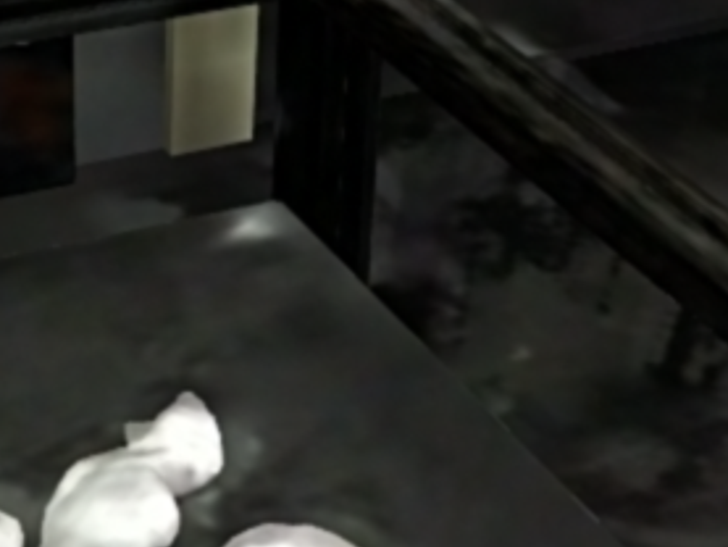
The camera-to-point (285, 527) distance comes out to 0.520 metres.
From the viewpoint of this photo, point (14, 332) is 0.610 metres away.
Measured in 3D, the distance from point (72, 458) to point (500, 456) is 0.109 metres.
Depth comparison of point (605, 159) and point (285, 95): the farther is point (285, 95).
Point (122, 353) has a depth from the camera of 0.604 metres.
